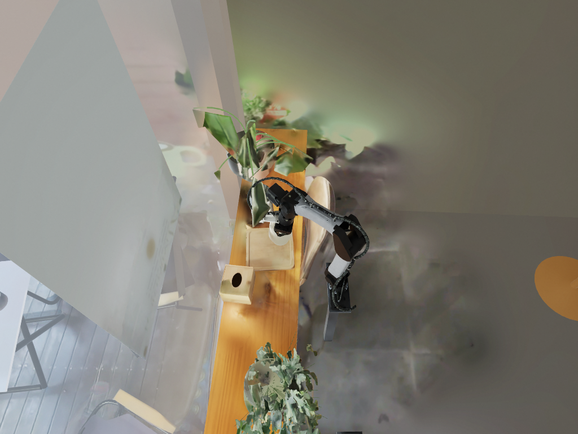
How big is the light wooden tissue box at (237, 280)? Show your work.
True size ≈ 14.6 cm
Edge pixels: (235, 302), (239, 265)
Apparent size = √((239 − 235)² + (302 − 265)²) = 37 px
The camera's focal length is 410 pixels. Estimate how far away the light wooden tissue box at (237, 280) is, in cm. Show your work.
Distance from the camera = focal length × true size ÷ apparent size = 410 × 14.6 ÷ 37 = 161.8 cm
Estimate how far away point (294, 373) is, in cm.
130.2
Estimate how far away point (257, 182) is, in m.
1.38
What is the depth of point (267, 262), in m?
1.71
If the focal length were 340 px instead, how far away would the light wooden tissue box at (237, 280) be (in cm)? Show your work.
Distance from the camera = focal length × true size ÷ apparent size = 340 × 14.6 ÷ 37 = 134.2 cm
